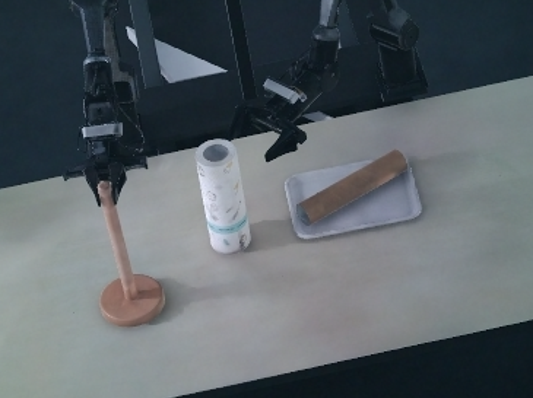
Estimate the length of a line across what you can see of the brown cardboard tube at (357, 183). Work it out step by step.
Physical span ~ 24.9 cm
Edge pixels: (299, 217), (404, 157)
Span in the image = sqrt((404 - 299)**2 + (217 - 157)**2) = 121 px
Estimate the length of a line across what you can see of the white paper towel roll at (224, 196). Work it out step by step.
Physical span ~ 8.2 cm
Edge pixels: (203, 200), (243, 193)
Span in the image = sqrt((243 - 203)**2 + (200 - 193)**2) = 41 px
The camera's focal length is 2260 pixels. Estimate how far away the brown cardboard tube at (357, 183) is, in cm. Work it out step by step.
Depth = focal length * physical span / span in the image = 2260 * 24.9 / 121 = 465.1 cm
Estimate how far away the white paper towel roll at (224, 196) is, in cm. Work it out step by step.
Depth = focal length * physical span / span in the image = 2260 * 8.2 / 41 = 452.0 cm
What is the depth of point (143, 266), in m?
4.581
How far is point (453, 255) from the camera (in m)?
4.478
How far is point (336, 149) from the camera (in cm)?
475.8
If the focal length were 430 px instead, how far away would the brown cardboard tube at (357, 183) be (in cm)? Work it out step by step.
Depth = focal length * physical span / span in the image = 430 * 24.9 / 121 = 88.5 cm
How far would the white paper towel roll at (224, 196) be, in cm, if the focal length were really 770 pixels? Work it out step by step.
Depth = focal length * physical span / span in the image = 770 * 8.2 / 41 = 154.0 cm
